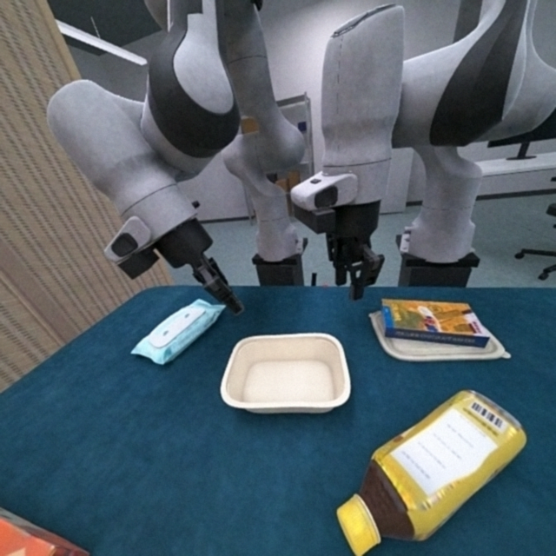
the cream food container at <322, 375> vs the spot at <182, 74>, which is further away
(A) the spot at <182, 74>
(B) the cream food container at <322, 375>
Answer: B
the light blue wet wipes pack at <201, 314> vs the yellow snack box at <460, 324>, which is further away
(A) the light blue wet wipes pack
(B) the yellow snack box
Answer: A
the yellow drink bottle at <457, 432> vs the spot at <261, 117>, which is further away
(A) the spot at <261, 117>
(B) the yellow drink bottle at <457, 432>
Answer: A
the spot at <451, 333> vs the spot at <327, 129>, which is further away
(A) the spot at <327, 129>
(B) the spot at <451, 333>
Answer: B
